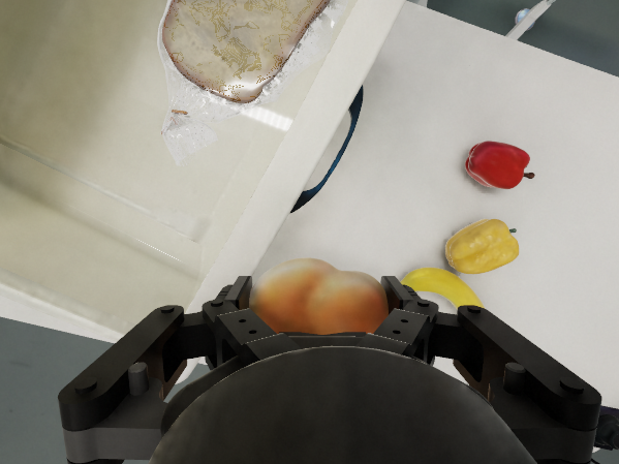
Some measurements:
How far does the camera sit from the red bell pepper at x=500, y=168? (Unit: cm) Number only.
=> 46.6
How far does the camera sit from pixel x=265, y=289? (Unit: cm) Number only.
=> 16.4
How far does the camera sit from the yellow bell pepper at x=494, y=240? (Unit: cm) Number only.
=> 47.4
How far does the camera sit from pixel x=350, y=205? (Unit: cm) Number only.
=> 51.4
